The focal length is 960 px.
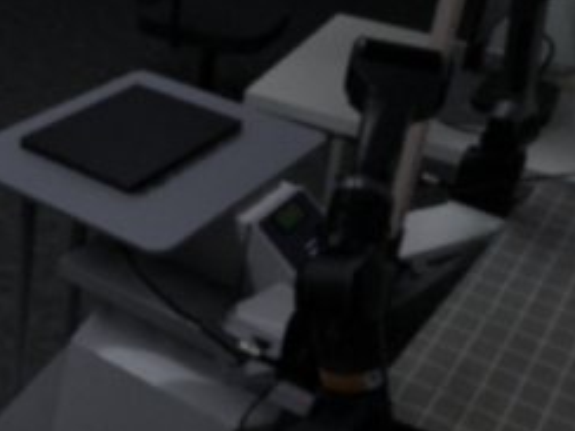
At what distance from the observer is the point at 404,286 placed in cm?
166.6

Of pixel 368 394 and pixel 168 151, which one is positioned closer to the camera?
pixel 368 394

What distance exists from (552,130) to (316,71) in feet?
1.587

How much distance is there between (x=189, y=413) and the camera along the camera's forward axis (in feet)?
4.791

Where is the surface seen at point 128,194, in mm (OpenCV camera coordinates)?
(-239, -32, 1428)

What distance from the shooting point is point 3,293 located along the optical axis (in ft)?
8.032

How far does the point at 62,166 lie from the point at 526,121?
2.424 feet

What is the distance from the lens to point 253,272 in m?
1.471

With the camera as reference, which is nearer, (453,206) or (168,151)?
(168,151)

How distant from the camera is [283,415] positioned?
58.53 inches

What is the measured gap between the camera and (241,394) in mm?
1470

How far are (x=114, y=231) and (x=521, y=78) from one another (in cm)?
67.3

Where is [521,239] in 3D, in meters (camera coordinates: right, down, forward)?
(0.360, 0.036, 1.609)

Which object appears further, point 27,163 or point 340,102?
point 340,102

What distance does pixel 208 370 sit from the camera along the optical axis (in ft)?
4.920

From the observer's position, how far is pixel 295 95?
1991 millimetres

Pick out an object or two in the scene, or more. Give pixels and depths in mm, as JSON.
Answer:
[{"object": "laptop computer", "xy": [111, 140], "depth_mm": 1532}]

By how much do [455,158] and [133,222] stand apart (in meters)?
0.754
